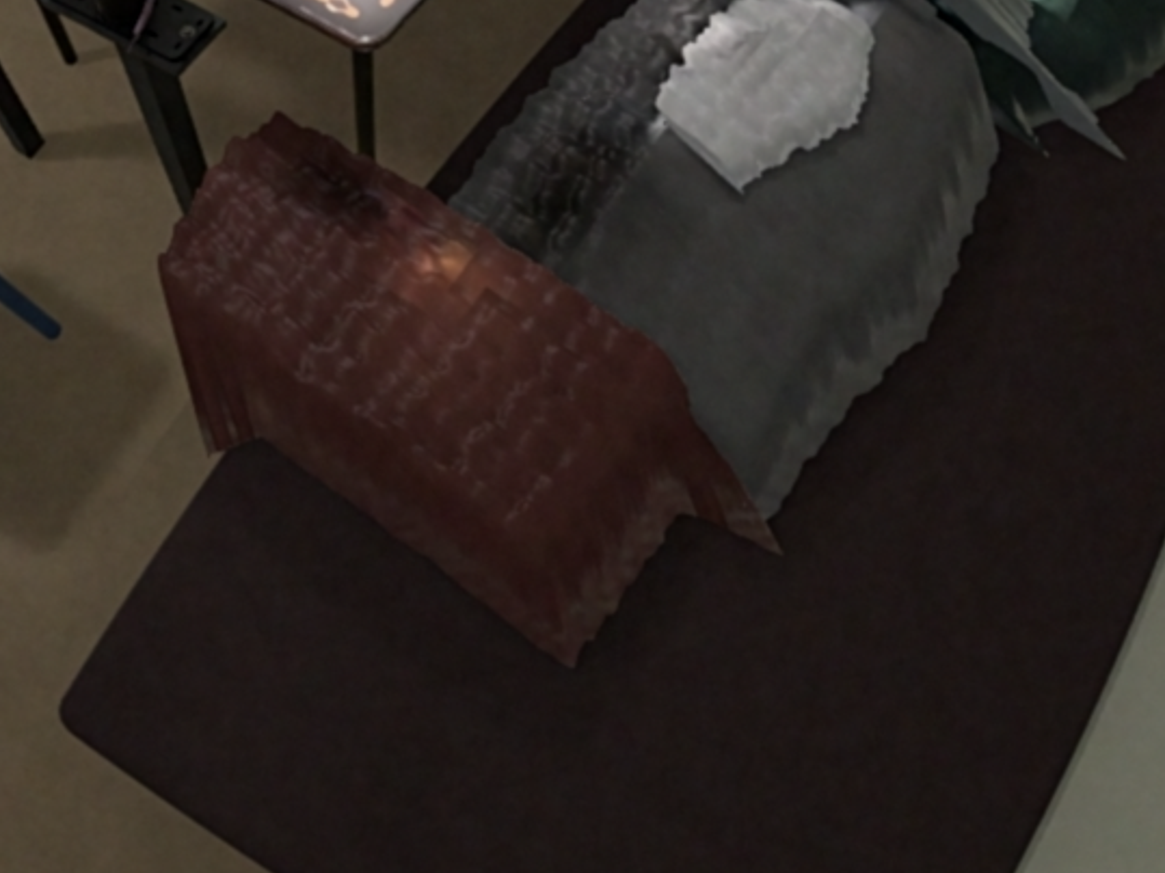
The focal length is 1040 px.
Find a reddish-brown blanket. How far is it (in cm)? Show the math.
Position in the image: (496, 398)
Edge pixels: (171, 238), (666, 527)
Apparent size = √((666 - 171)² + (527 - 238)²) = 573 px
Real size ≈ 65.7 cm
Distance = focal length × real size / apparent size = 1040 × 65.7 / 573 = 119.2 cm
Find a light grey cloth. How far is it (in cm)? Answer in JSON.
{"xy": [761, 55], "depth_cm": 114.2}
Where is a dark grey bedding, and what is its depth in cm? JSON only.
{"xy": [802, 281], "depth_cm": 116.0}
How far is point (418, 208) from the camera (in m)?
1.107
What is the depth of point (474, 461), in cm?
107.7
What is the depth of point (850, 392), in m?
1.298
